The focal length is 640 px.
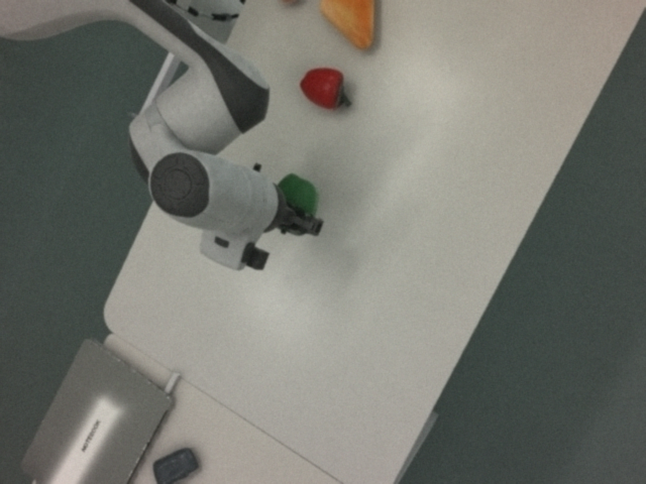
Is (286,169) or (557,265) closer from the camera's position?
(286,169)

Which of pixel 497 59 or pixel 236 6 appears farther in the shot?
pixel 236 6

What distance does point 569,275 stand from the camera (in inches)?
67.75

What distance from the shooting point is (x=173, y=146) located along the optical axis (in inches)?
27.68

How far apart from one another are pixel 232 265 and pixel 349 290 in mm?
266

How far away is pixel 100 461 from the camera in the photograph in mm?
1139

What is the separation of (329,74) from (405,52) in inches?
5.15

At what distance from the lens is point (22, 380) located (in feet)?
7.37

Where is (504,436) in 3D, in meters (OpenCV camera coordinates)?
(0.498, 0.534, 1.752)

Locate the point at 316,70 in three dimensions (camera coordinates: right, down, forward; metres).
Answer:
(-0.010, -0.274, 1.014)

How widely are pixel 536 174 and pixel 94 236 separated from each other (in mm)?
1653

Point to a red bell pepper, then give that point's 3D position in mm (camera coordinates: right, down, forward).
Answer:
[329, 83], at (10, -248, 997)

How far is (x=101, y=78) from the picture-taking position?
2206 millimetres

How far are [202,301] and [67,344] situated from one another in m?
1.30

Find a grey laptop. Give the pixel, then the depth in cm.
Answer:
(101,405), 114.4 cm

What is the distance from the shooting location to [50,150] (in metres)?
2.26

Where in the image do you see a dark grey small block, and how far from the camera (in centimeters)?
[180,471], 108.3 centimeters

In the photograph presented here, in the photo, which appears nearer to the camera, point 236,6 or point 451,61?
point 451,61

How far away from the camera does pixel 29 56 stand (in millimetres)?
2304

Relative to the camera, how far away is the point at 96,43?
2219 mm
